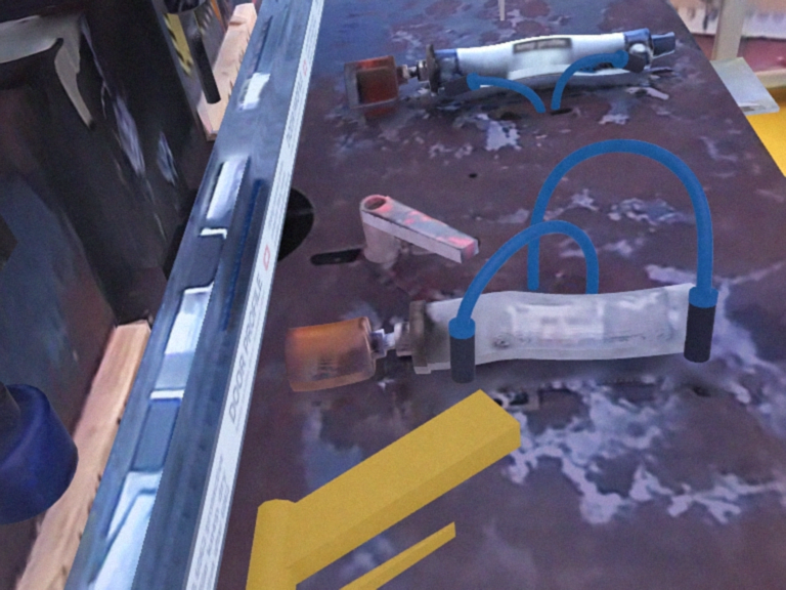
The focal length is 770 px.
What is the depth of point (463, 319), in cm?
32.7
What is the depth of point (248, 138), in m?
0.48
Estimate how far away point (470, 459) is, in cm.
31.5
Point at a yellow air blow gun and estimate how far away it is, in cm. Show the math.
Location: (288, 541)
Edges: (249, 565), (500, 405)
Size in pixels = √((500 − 249)² + (565 − 405)²) = 298 px
True size ≈ 12.0 cm
Depth = focal length × true size / size in pixels = 770 × 12.0 / 298 = 31.0 cm
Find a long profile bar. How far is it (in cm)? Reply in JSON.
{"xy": [193, 424], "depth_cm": 32.2}
